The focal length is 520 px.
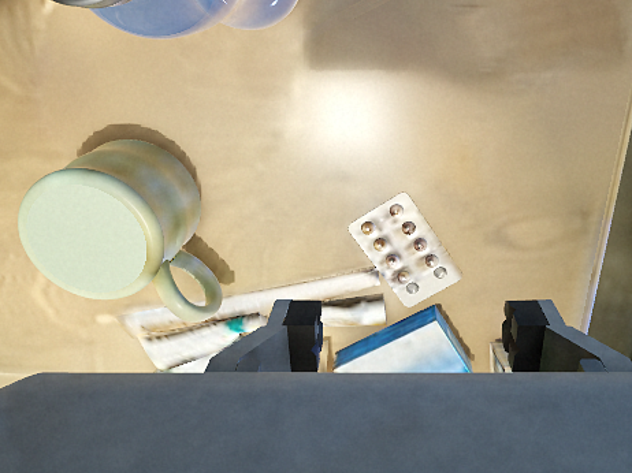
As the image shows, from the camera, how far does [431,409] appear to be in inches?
4.25

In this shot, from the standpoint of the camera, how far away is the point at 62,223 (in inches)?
14.97

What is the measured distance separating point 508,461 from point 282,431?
4.4cm

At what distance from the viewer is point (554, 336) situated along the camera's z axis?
0.470 ft

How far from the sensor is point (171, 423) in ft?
0.37

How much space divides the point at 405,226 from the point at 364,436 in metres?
0.33

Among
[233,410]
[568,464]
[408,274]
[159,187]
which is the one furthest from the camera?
[408,274]

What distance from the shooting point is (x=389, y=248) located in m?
0.44

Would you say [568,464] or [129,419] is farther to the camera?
[129,419]

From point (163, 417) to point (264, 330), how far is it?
0.05 m

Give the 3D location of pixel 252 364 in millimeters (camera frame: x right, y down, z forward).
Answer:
(-16, 33, 139)

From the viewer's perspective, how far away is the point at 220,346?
1.603ft

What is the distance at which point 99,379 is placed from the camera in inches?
5.01

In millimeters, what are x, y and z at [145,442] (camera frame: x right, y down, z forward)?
(-32, 40, 108)

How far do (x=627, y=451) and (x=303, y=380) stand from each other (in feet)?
0.22

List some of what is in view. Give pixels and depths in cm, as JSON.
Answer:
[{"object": "pale green mug", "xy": [93, 224], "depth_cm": 37.7}, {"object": "small white ointment tube", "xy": [374, 305], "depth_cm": 45.5}, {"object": "medicine blister pack", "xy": [398, 242], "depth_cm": 43.5}]

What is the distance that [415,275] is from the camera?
0.45 meters

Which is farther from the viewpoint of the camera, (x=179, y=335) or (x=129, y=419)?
(x=179, y=335)
